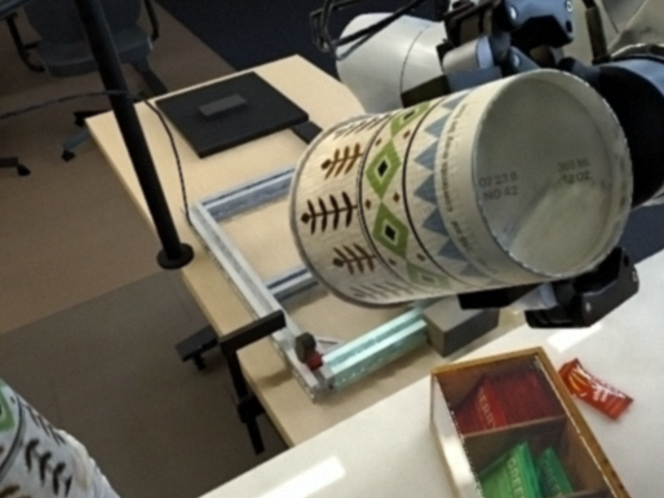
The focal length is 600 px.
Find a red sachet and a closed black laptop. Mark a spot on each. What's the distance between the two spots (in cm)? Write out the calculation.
Red sachet: at (574, 378), depth ≈ 65.0 cm
Closed black laptop: at (269, 120), depth ≈ 139.4 cm
Offset in the image plane ≈ 63.7 cm
Depth offset = 139.4 - 65.0 = 74.4 cm
Straight-line distance = √(offset in the image plane² + depth offset²) = √(63.7² + 74.4²) = 97.9 cm
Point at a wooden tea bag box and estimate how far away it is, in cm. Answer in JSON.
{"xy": [527, 467], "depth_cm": 48.2}
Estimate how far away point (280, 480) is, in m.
0.594
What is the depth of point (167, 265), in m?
1.051
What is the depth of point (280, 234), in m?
1.111
